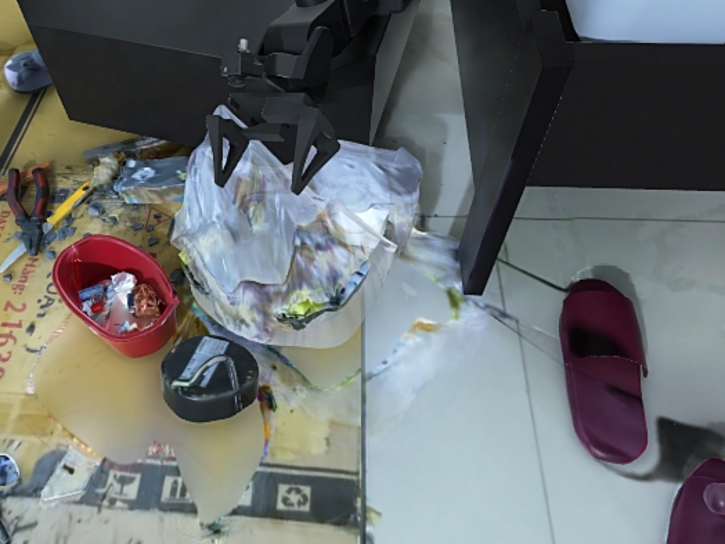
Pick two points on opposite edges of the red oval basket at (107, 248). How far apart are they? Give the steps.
True size ≈ 20.1 cm
Opposite edges: (69, 245), (170, 337)
Apparent size = √((170 − 69)² + (337 − 245)²) = 137 px
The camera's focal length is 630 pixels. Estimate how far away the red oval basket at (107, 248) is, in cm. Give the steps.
Depth = focal length × true size / apparent size = 630 × 20.1 / 137 = 92.4 cm
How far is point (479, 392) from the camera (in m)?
0.842
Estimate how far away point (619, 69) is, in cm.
62.6
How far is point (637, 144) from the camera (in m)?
0.706
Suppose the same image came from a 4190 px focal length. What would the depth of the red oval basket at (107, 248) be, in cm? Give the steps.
Depth = focal length × true size / apparent size = 4190 × 20.1 / 137 = 614.7 cm
